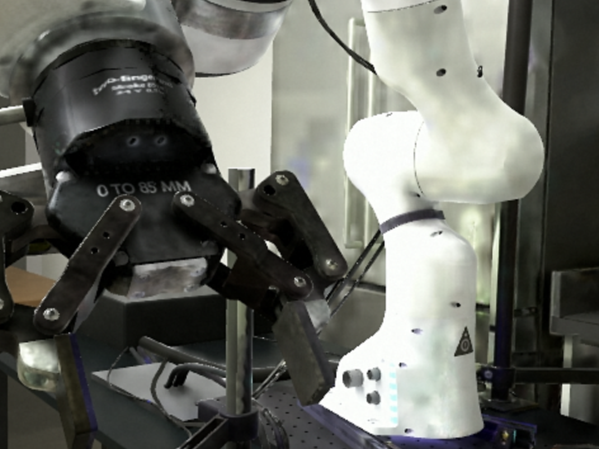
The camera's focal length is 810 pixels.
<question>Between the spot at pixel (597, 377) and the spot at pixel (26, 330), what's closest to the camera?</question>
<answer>Of the spot at pixel (597, 377) and the spot at pixel (26, 330), the shallower in depth is the spot at pixel (26, 330).</answer>
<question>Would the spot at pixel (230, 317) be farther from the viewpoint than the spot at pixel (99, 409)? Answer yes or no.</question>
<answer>no</answer>
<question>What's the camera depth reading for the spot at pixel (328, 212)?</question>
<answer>The spot at pixel (328, 212) lies at roughly 224.7 cm from the camera.</answer>
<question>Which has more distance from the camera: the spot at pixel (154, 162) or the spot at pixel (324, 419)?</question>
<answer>Between the spot at pixel (324, 419) and the spot at pixel (154, 162), the one lying at greater depth is the spot at pixel (324, 419).</answer>
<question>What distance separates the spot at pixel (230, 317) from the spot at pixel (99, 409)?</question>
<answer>The spot at pixel (99, 409) lies at a distance from the spot at pixel (230, 317) of about 39.7 cm.</answer>
